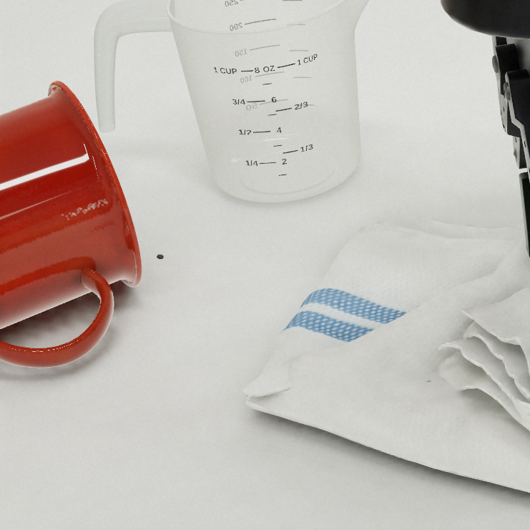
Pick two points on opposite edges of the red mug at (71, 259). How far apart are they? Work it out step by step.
True size ~ 10.7 cm
Edge pixels: (71, 90), (71, 362)
Apparent size = 362 - 90 = 272 px
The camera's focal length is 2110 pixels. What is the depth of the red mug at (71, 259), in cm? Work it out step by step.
Depth = focal length * true size / apparent size = 2110 * 10.7 / 272 = 83.0 cm
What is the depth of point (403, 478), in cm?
73.1
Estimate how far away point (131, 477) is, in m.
0.75
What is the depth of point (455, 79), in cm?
102.1
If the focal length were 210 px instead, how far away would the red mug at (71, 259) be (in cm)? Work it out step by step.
Depth = focal length * true size / apparent size = 210 * 10.7 / 272 = 8.3 cm
